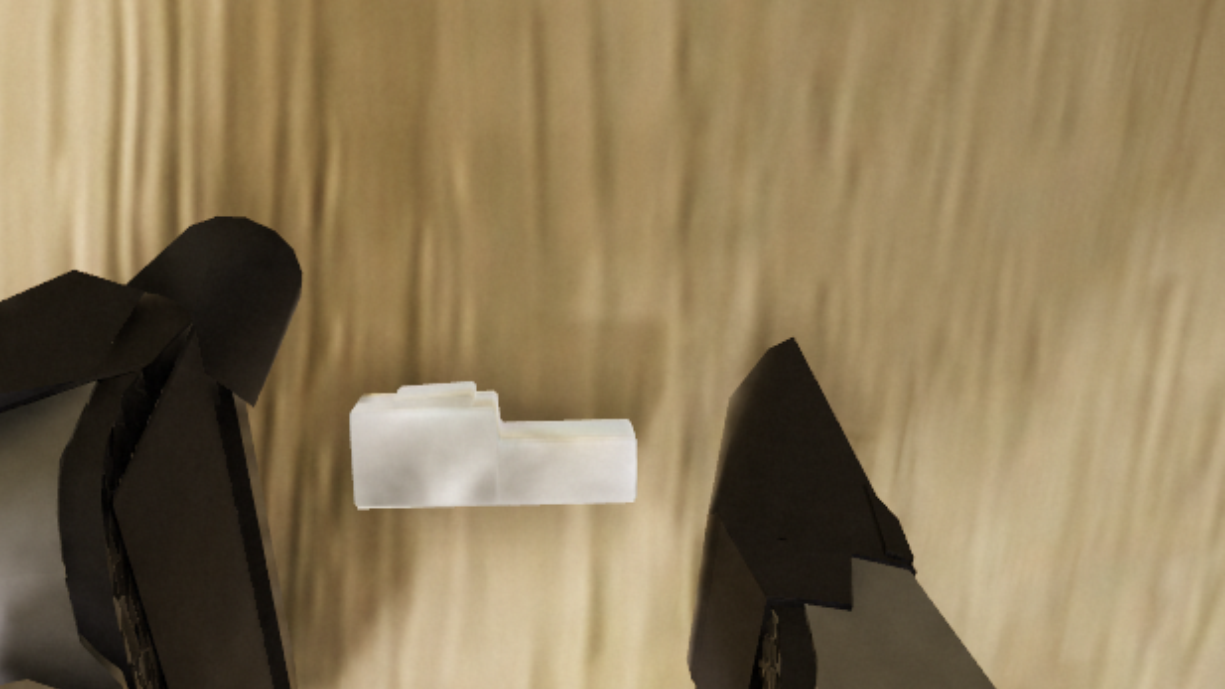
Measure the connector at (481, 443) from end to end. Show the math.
True size ≈ 2.5 cm
Opposite edges: (351, 446), (635, 440)
Size in pixels = √((635 - 351)² + (446 - 440)²) = 284 px
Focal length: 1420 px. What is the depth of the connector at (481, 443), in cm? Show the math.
Depth = focal length × true size / size in pixels = 1420 × 2.5 / 284 = 12.5 cm
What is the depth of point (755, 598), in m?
0.105
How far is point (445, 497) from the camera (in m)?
0.129
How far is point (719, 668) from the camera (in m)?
0.117
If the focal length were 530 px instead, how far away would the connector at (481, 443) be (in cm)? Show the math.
Depth = focal length × true size / size in pixels = 530 × 2.5 / 284 = 4.7 cm
